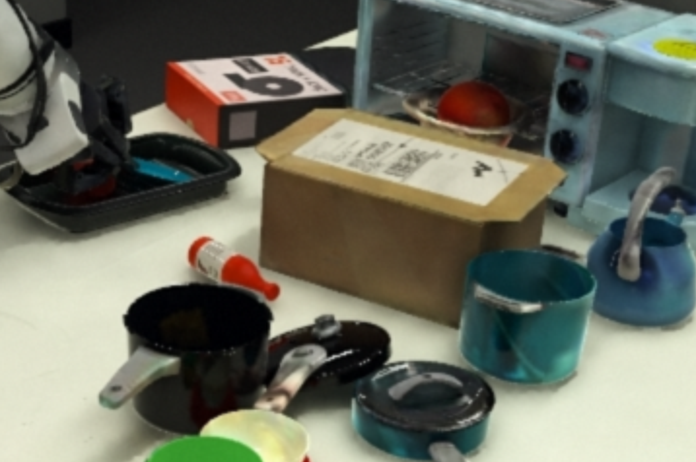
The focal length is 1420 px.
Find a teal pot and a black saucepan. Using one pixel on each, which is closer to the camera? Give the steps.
Teal pot: pixel (541, 307), depth ≈ 118.4 cm
Black saucepan: pixel (179, 354), depth ≈ 106.9 cm
Compare the depths: 106.9 < 118.4
Closer: black saucepan
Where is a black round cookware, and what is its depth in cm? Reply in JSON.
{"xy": [315, 354], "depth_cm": 116.7}
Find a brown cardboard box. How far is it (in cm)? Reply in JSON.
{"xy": [465, 200], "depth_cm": 128.2}
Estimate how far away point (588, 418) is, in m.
1.20
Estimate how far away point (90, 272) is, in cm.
135.3
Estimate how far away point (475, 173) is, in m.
1.33
